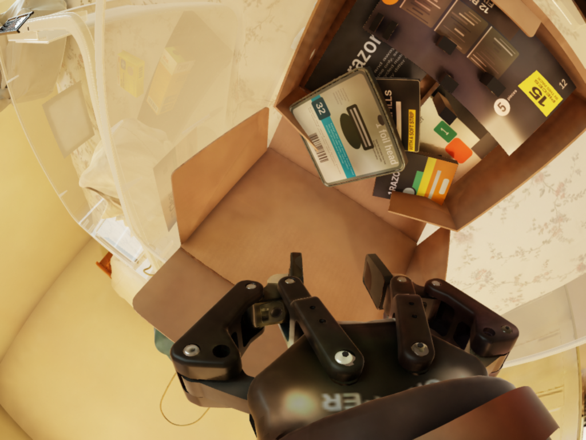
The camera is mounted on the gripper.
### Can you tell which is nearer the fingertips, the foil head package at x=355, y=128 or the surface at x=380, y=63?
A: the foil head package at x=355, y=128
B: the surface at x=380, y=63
A

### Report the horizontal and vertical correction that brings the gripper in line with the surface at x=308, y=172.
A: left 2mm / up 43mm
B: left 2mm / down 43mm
A

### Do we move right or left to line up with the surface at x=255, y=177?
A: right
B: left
B

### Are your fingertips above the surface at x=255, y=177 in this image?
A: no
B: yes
A

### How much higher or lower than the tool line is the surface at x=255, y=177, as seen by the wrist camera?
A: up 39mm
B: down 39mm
A

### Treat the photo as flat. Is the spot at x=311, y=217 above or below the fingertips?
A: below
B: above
B

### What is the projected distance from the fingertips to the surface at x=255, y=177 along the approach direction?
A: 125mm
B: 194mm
B

